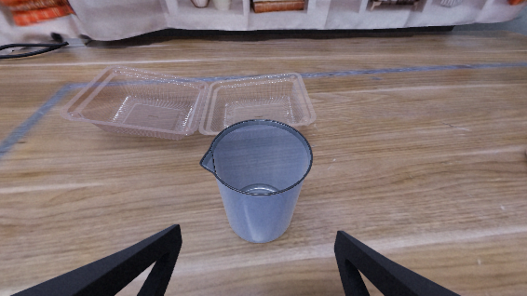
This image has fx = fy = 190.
> How far are the tips of the gripper jaws from the point at (513, 185)?
[A] 34 cm
[B] 65 cm
[A] 34 cm
> I need to line up with the transparent measuring cup seen at (252, 191). How far sideways? Round it.
1 cm to the left
> Along the gripper frame's vertical axis, how far is the clear clamshell container seen at (114, 97) from where the gripper points?
[A] 6 cm down
[B] 6 cm up
[B] 6 cm up
> What is the projected distance from the fingertips to the clear clamshell container seen at (114, 97) along the approach direction?
[A] 68 cm
[B] 38 cm
[C] 21 cm
[D] 12 cm
[C] 21 cm
> What's the offset between my fingertips and the point at (328, 108), per axis of my own frame?
[A] 11 cm to the left, 4 cm up, 26 cm forward
[B] 11 cm to the left, 4 cm down, 26 cm forward
[C] 11 cm to the right, 4 cm down, 26 cm forward
[D] 11 cm to the right, 4 cm up, 26 cm forward
[D] 11 cm to the right, 4 cm up, 26 cm forward
> For alignment with the clear clamshell container seen at (114, 97), would you move the gripper left or right?
[A] left
[B] right
[A] left
> Project the fingertip-to-transparent measuring cup seen at (252, 191) vector onto the approach axis: how long is it?
[A] 11 cm
[B] 5 cm
[A] 11 cm
